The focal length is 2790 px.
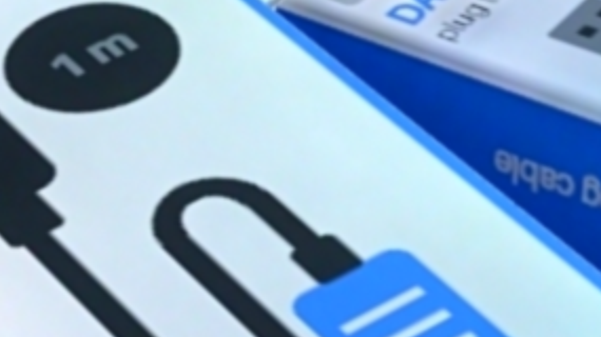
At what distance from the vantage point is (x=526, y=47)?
1.197ft

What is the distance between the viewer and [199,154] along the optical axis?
31.2 cm

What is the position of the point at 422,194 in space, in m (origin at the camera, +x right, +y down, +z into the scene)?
(0.013, 0.003, 0.303)

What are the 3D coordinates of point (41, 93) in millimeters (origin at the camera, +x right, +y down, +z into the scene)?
(-30, -9, 324)

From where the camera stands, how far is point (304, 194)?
12.01 inches

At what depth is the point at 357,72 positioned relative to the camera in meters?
0.372

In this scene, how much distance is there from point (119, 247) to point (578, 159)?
78 millimetres

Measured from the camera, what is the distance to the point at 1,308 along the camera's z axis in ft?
0.969

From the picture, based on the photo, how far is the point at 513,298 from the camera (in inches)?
11.37

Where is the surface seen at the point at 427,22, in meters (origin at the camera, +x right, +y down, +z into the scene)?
(0.017, -0.019, 0.371)

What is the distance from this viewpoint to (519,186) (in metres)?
0.363

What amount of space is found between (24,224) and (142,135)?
1.9 centimetres

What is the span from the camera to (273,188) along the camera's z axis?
1.005 feet

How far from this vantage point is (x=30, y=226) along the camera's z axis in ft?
1.002
